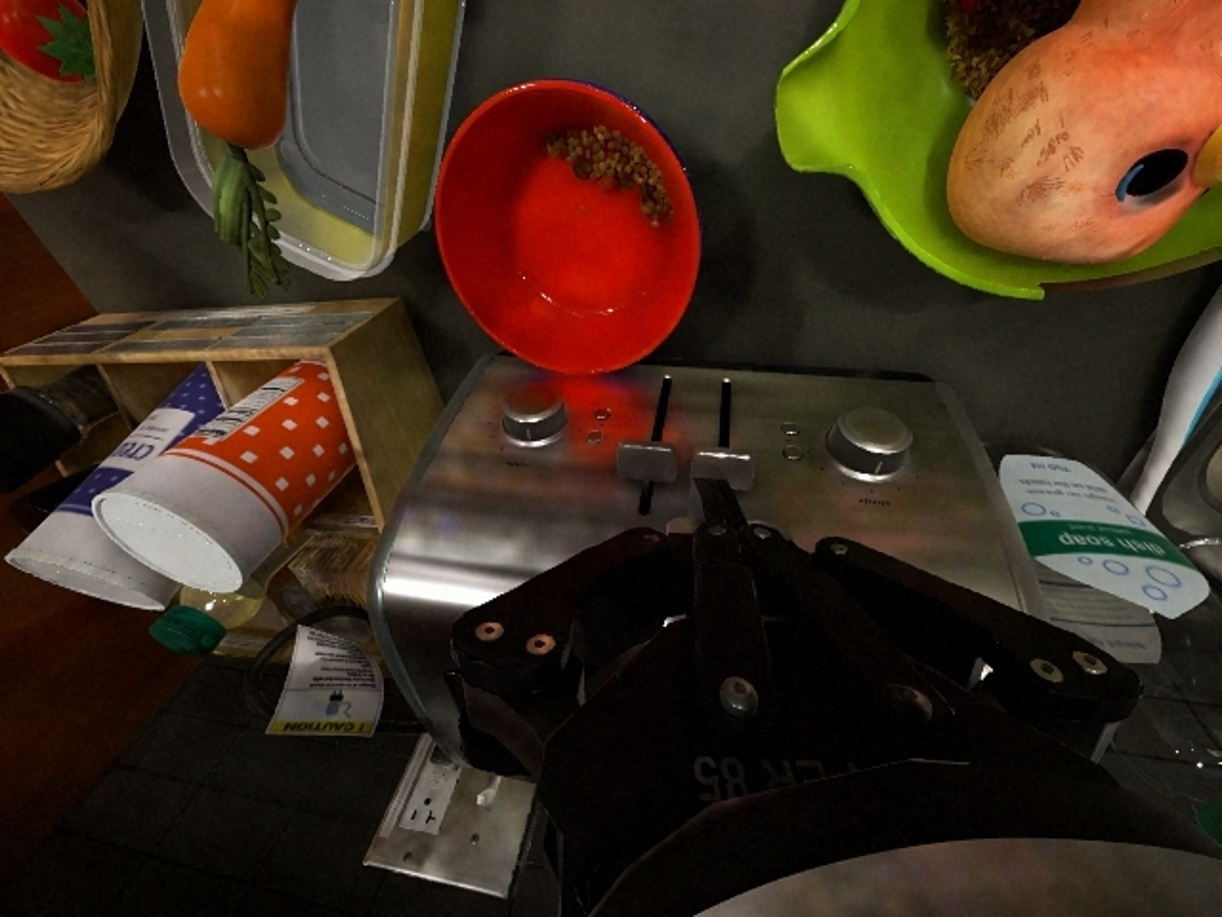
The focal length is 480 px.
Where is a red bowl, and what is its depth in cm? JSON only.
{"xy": [590, 295], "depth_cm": 30.3}
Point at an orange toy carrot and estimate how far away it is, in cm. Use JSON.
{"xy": [252, 77], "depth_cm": 21.9}
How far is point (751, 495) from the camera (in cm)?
21.9
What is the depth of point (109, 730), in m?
0.432
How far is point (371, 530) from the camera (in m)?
0.375
